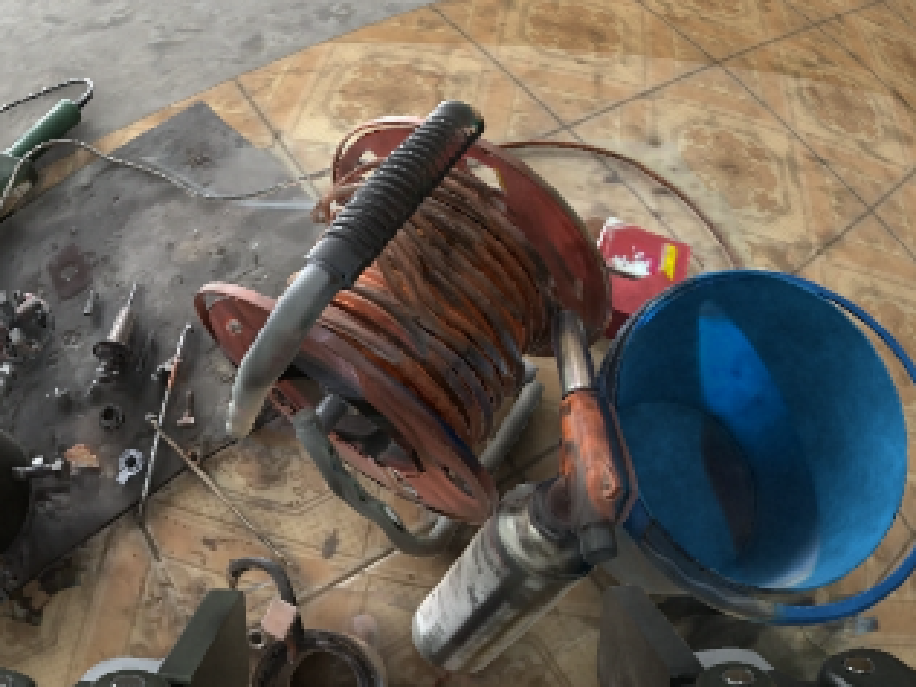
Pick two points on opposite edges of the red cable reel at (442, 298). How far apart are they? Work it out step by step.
Real span ≈ 20.9 cm
Endpoints: (304, 446), (550, 185)
Apparent span = √((550 − 304)² + (446 − 185)²) = 359 px
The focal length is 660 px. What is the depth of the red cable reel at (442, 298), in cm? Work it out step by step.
Depth = focal length × real span / apparent span = 660 × 20.9 / 359 = 38.4 cm
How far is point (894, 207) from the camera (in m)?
0.698
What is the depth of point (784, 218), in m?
0.681
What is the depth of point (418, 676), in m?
0.459
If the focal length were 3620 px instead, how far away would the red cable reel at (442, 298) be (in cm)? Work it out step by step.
Depth = focal length × real span / apparent span = 3620 × 20.9 / 359 = 210.7 cm
